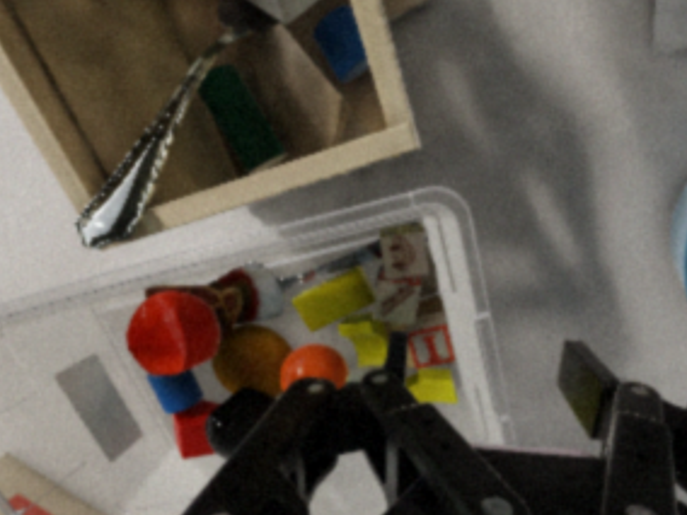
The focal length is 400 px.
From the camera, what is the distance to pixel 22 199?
357 mm

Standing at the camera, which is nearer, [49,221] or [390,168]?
[390,168]

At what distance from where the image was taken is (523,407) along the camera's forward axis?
12.17 inches

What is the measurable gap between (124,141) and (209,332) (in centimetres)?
13.6

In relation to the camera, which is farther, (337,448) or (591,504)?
(337,448)

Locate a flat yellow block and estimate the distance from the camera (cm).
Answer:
(344, 286), 30.0 cm

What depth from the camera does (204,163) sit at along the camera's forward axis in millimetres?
275

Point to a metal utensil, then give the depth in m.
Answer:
[112, 211], 0.176 m

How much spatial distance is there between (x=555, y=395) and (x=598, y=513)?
0.936 ft

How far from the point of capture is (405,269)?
266 mm

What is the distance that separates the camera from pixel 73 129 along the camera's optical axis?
194mm

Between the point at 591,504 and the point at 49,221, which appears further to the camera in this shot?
the point at 49,221

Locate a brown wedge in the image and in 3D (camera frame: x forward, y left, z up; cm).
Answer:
[289, 71], at (25.2, 2.4, 9.9)

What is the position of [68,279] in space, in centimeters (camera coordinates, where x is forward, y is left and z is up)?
(36.6, 21.3, -2.7)

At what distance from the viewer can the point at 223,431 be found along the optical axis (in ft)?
0.971

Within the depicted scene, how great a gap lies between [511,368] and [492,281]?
0.080m

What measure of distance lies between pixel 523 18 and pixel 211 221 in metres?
0.256

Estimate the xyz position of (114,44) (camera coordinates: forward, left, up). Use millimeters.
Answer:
(237, 105, 98)

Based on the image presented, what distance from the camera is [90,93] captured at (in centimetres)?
20.7

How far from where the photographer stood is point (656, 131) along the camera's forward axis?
0.252 meters
